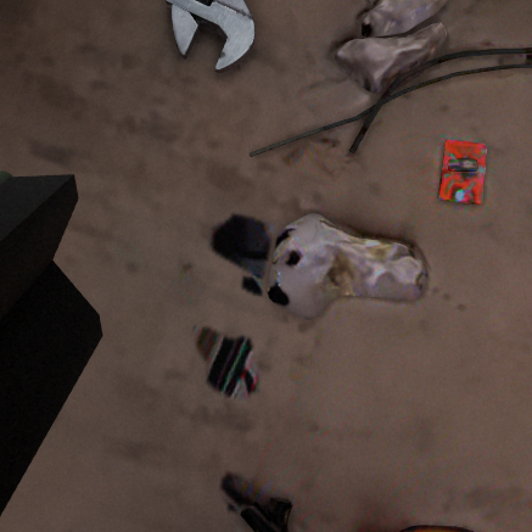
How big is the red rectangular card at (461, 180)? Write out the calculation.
Physical size ≈ 6.9 cm
Opposite edges: (459, 203), (467, 141)
Apparent size = √((467 - 459)² + (203 - 141)²) = 63 px
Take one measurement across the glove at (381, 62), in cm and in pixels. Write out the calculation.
Physical size ≈ 10.7 cm
Opposite edges: (344, 70), (439, 51)
Apparent size = √((439 - 344)² + (70 - 51)²) = 97 px
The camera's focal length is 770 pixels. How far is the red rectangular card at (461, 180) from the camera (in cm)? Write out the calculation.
Distance = focal length × physical size / apparent size = 770 × 6.9 / 63 = 84.3 cm
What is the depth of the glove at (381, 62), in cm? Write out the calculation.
Distance = focal length × physical size / apparent size = 770 × 10.7 / 97 = 84.9 cm
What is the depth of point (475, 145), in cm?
83.5
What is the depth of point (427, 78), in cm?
84.1
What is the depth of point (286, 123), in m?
0.817
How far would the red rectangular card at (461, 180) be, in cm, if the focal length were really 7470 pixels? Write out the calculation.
Distance = focal length × physical size / apparent size = 7470 × 6.9 / 63 = 818.1 cm
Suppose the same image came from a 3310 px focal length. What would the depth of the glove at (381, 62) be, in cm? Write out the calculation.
Distance = focal length × physical size / apparent size = 3310 × 10.7 / 97 = 365.1 cm
